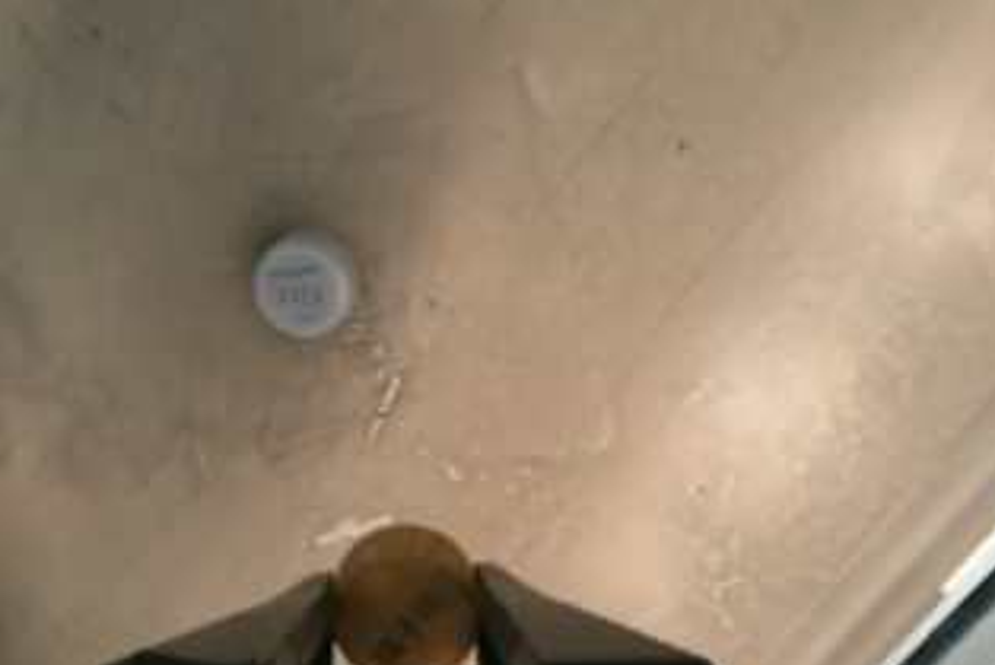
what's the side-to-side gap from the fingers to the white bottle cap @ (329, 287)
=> Left: 2.3 cm.
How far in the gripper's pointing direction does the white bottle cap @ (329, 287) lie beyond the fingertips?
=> Approximately 10.1 cm.
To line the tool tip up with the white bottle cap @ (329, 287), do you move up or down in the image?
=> Up.
